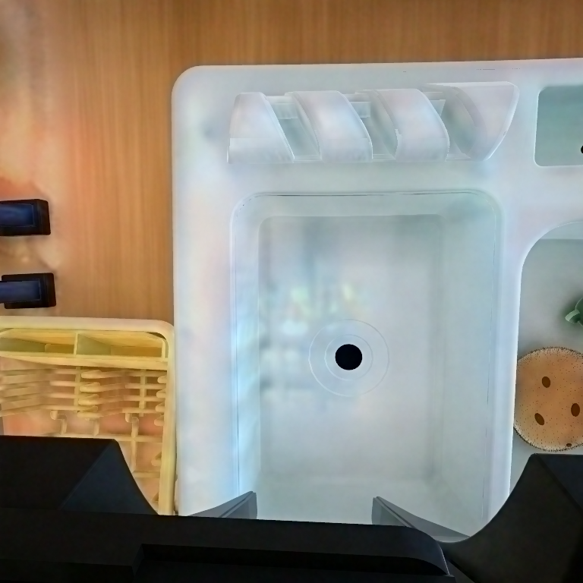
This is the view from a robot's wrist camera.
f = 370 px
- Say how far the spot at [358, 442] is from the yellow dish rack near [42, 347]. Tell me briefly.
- approx 23.1 cm
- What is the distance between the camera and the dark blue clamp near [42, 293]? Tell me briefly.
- 25.6 cm or so.
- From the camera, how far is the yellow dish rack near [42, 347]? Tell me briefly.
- It's roughly 26.4 cm from the lens.
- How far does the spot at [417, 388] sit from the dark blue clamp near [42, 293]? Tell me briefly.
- Just about 26.0 cm.
